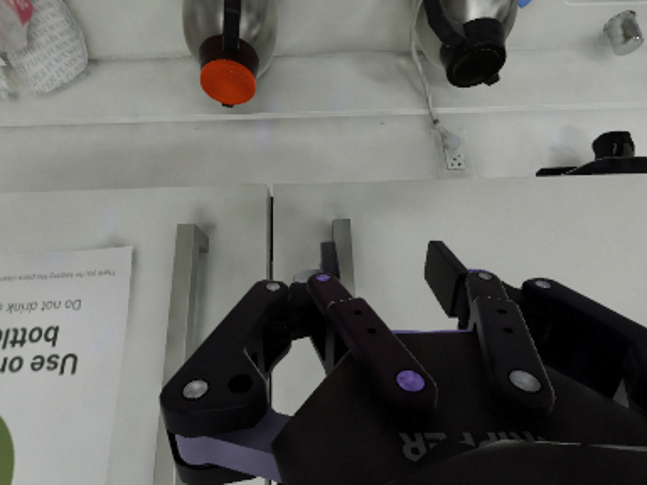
[request] How far do you reckon the spot at pixel (278,410) is from the white printed packaging at (53,56)? No need to be exact.
[reply] 79 cm
[request] Is the distance from the camera to the spot at pixel (449,440) smaller than the distance from the camera to the spot at pixel (27,221)?
[reply] Yes
[request] Range to the spot at pixel (120,384)? No need to be exact.
[reply] 22 cm
